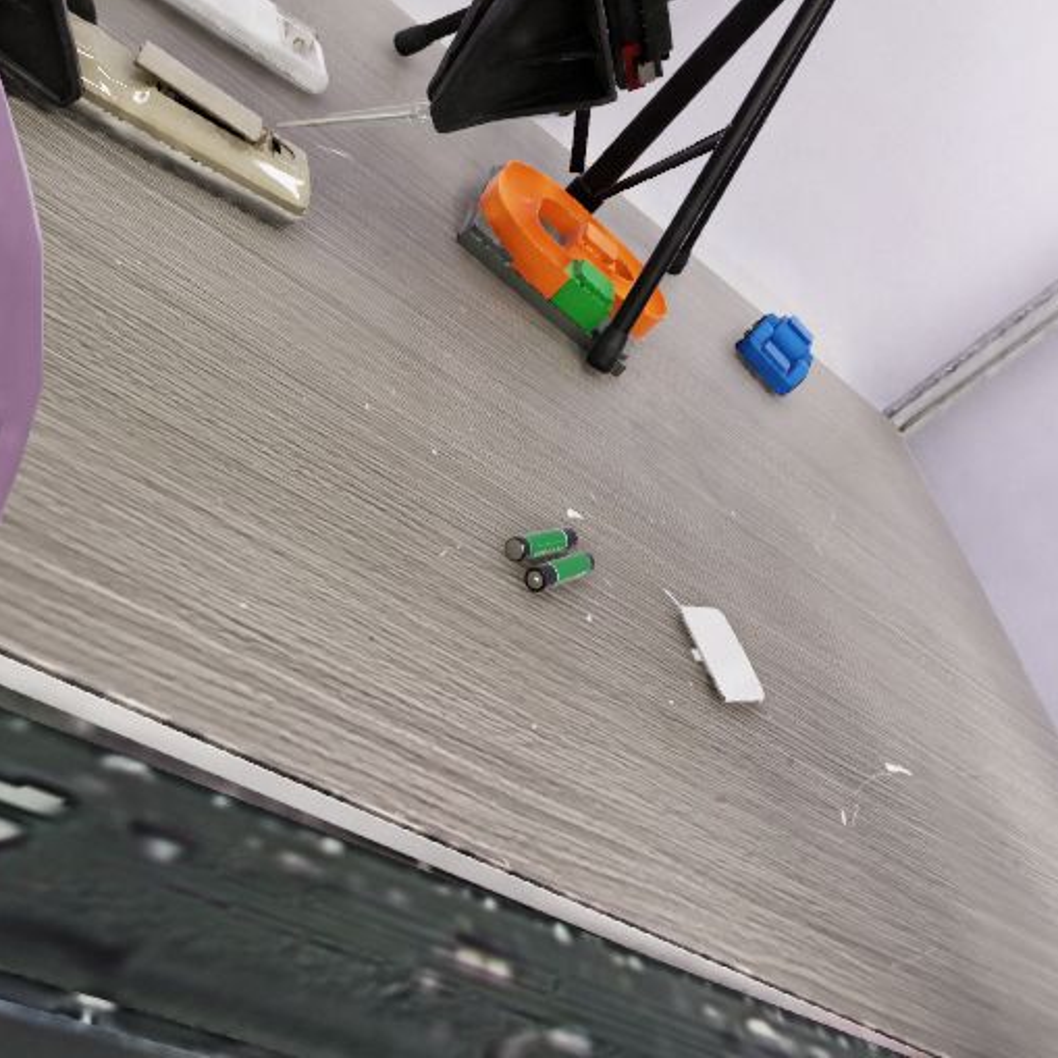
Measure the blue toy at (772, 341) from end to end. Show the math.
Real size ≈ 5.9 cm
Opposite edges: (754, 323), (806, 375)
Size in pixels = √((806 − 754)² + (375 − 323)²) = 74 px
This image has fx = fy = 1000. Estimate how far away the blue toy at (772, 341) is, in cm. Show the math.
Distance from the camera = focal length × real size / size in pixels = 1000 × 5.9 / 74 = 79.7 cm
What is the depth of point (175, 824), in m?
0.237
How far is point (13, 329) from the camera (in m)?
0.094
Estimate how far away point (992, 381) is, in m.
1.045
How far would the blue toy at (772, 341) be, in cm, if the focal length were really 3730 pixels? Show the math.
Distance from the camera = focal length × real size / size in pixels = 3730 × 5.9 / 74 = 297.4 cm
